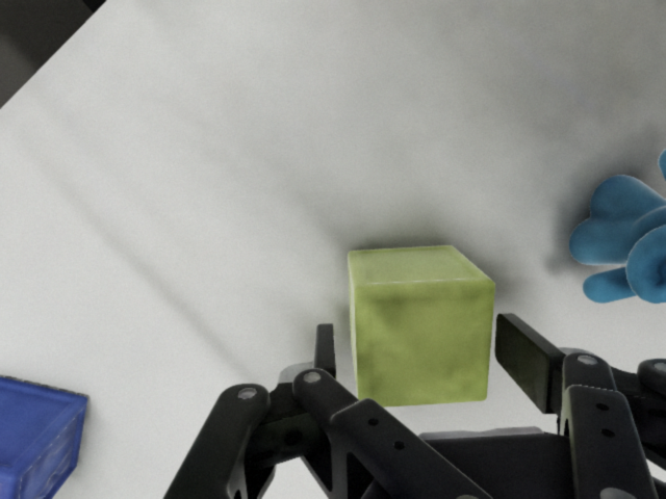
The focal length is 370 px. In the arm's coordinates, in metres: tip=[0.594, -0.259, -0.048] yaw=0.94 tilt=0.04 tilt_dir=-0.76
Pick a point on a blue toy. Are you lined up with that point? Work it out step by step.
Blue toy: pixel (633, 213)
Spot straight below the gripper: (395, 296)
Offset right in the image ≈ 0.103 m
Offset up in the image ≈ 0.044 m
Image right, in the arm's axes = (cos(yaw), sin(yaw)) = (cos(0.94), sin(0.94)) = (0.590, 0.808)
Image up, in the arm's axes = (-sin(yaw), cos(yaw)) = (-0.808, 0.590)
Move = offset right × image right + offset up × image up = 0.103 × (0.590, 0.808) + 0.044 × (-0.808, 0.590) = (0.025, 0.109) m
Target = tip + move = (0.594, -0.259) + (0.025, 0.109) = (0.619, -0.150) m
Distance to move = √(0.025² + 0.109²) = 0.112 m
Lined up (within 0.02 m)? 0.112 ≥ 0.02, so no
